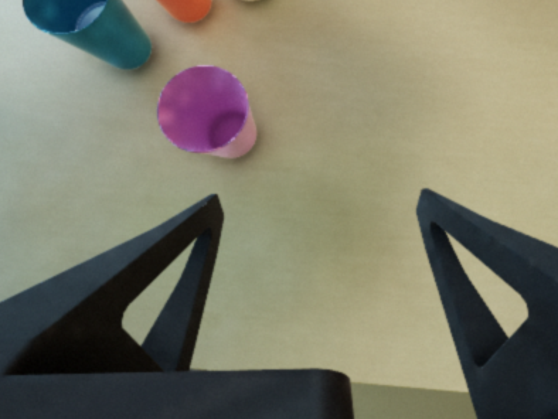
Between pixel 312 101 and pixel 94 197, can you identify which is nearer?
pixel 312 101

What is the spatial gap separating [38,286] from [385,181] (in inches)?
11.05

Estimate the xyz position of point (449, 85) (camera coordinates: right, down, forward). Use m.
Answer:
(0.209, -0.151, 0.263)

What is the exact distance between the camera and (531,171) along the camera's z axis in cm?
25.2

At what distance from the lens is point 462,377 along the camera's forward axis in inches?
10.78

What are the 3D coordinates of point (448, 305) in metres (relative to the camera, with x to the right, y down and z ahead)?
(0.065, 0.034, 0.094)

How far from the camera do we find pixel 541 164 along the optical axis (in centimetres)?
24.9

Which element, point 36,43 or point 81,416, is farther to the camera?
point 36,43

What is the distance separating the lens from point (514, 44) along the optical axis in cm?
24.8

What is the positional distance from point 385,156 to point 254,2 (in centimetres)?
25.3

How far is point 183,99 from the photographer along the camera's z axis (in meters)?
0.25

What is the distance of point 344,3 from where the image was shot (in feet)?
0.92

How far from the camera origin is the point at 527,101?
248 millimetres

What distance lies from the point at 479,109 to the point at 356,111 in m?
0.15

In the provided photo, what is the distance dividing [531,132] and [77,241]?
0.53 meters

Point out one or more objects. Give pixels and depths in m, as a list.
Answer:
- purple plastic cup (215,108): 0.287 m
- blue plastic cup (95,27): 0.242 m

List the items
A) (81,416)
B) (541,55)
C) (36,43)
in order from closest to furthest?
(81,416), (541,55), (36,43)

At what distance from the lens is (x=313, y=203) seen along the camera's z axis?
29.4 centimetres
